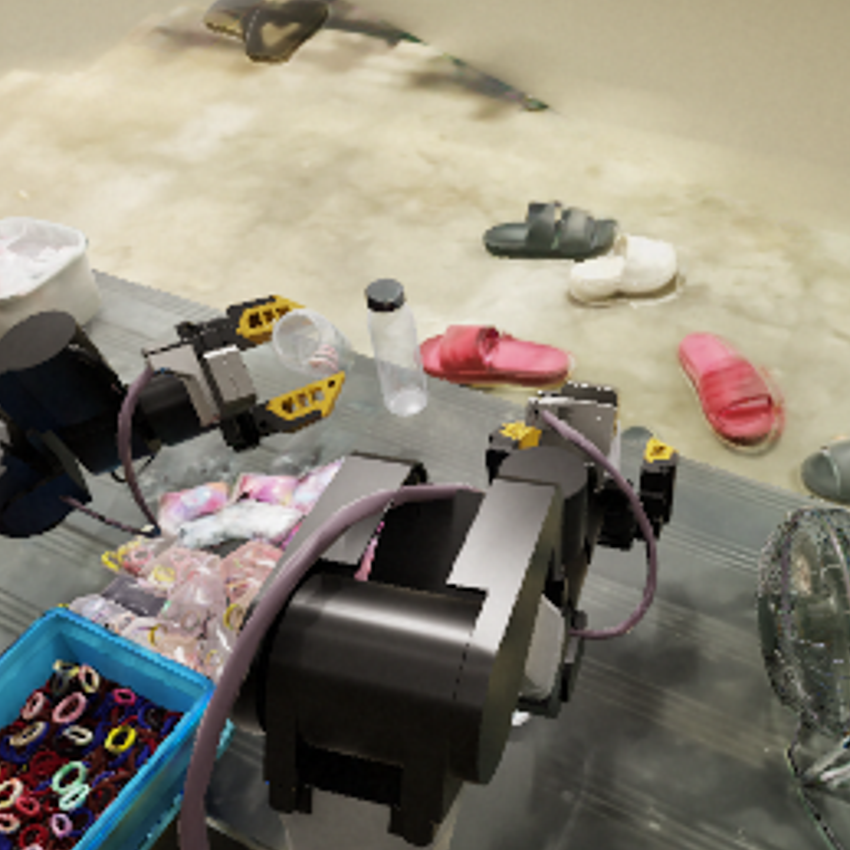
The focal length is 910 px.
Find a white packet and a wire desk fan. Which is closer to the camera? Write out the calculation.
White packet: pixel (188, 536), depth ≈ 81.4 cm
Wire desk fan: pixel (845, 625), depth ≈ 61.7 cm
Compare the depths: 61.7 < 81.4
Closer to the camera: wire desk fan
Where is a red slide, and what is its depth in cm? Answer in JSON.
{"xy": [703, 356], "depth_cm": 158.2}
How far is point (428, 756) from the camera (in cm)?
30.0
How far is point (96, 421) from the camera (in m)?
0.663
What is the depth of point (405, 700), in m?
0.298
